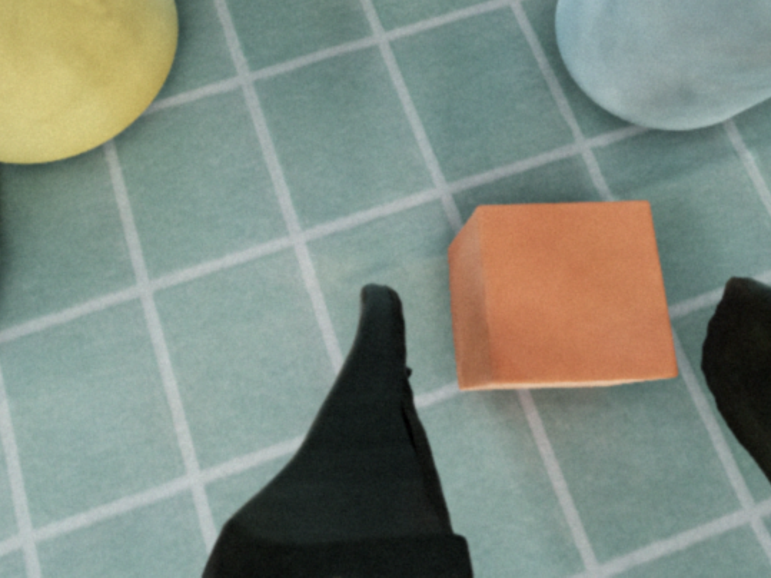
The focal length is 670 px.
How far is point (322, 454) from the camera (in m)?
0.07
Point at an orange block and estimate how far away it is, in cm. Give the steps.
Location: (547, 275)
Edges: (450, 299), (665, 290)
Apparent size = √((665 - 450)² + (299 - 290)²) = 215 px
Actual size ≈ 4.5 cm
Distance from the camera = focal length · actual size / apparent size = 670 · 4.5 / 215 = 14.0 cm
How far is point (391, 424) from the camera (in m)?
0.08
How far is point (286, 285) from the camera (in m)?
0.17
